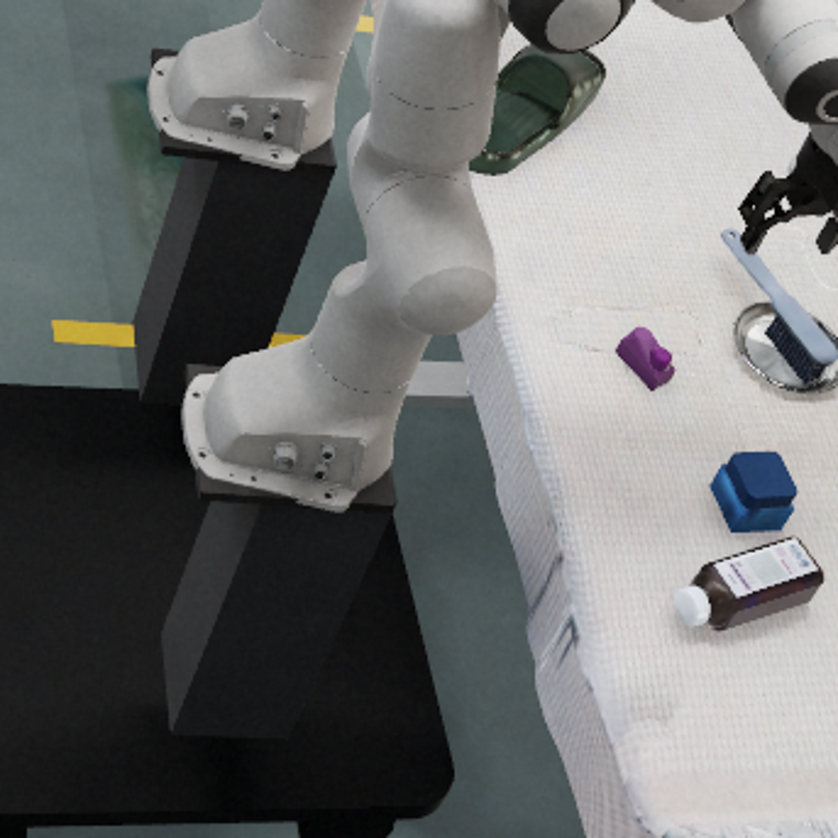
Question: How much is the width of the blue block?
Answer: about 0.3 ft

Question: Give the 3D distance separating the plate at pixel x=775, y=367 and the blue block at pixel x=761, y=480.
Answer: about 0.8 ft

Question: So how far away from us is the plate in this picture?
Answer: about 9.0 ft

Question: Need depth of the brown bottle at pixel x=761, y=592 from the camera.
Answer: about 7.9 ft

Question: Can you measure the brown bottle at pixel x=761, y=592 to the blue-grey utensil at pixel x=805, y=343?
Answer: about 1.3 ft

